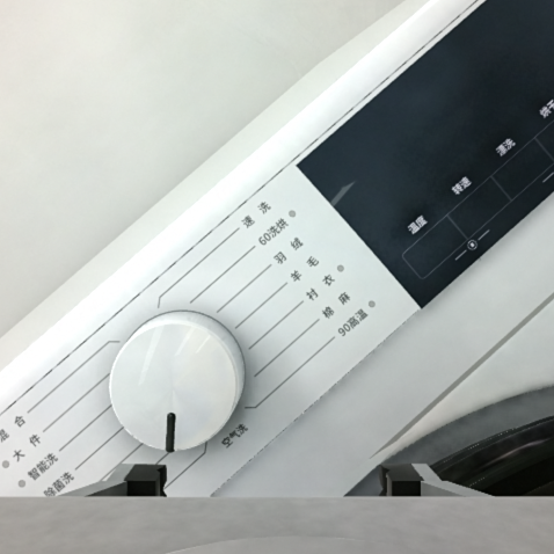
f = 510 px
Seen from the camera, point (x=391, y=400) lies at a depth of 234 mm.
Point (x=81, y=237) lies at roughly 738 mm from the camera.
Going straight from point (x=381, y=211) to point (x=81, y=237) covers 612 mm.
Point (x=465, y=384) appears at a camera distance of 238 mm.
